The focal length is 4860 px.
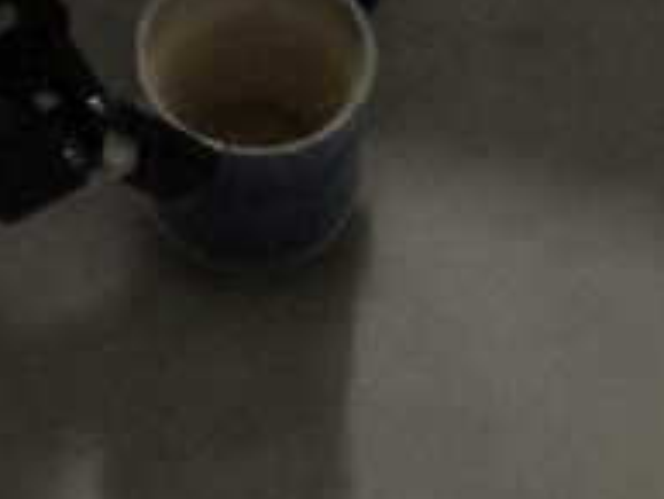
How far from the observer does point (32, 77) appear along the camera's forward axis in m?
1.186

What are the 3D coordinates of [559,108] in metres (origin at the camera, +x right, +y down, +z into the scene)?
(0.062, -0.038, 1.320)

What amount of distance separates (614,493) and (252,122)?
142 millimetres

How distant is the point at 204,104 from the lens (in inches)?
51.16

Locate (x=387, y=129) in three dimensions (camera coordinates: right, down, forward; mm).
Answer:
(15, -33, 1315)

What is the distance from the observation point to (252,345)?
1278 millimetres

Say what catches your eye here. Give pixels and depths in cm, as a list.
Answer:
- blue mug (273,208): 125.4 cm

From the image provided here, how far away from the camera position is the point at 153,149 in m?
1.215

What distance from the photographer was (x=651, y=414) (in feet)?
4.171

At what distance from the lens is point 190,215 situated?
1.265 meters

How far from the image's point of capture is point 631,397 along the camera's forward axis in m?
1.274

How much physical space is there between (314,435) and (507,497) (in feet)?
0.173

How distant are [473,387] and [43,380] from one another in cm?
11.3

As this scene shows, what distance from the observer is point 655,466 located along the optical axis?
126.3 centimetres

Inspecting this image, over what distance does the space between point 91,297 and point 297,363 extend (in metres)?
0.058
